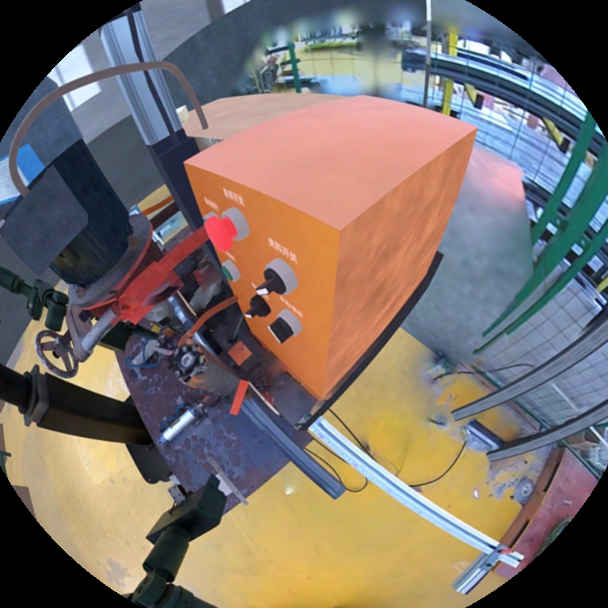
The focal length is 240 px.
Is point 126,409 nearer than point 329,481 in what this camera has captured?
No

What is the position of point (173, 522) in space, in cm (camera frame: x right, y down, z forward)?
(-19.4, 32.6, 20.6)

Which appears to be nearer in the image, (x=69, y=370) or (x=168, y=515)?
(x=168, y=515)

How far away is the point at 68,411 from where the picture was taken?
40.8cm

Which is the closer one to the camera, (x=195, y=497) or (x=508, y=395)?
(x=195, y=497)

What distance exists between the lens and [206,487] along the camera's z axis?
0.28 metres

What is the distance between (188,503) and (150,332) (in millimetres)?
456

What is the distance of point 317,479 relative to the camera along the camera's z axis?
40.6 centimetres

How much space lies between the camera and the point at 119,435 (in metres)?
0.63

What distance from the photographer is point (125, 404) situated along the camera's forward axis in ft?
2.41

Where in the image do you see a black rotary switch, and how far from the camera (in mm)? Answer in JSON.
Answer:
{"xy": [278, 326], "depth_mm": 232}

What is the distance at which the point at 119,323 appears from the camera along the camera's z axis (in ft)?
1.59

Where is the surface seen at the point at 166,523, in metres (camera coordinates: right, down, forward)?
(-0.213, 0.341, 0.209)

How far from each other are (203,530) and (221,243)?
39.1 centimetres

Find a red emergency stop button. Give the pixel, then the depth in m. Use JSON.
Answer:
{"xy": [218, 237], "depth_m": 0.167}

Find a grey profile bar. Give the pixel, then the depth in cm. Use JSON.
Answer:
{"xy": [468, 410], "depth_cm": 92.7}

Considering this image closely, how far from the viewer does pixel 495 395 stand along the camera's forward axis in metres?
0.74

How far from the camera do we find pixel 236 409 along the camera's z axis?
13.81 inches

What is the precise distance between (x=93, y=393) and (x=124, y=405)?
174 millimetres

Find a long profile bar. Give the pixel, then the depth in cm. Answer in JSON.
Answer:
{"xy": [252, 404], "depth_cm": 51.0}

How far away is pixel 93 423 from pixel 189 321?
1.752 feet
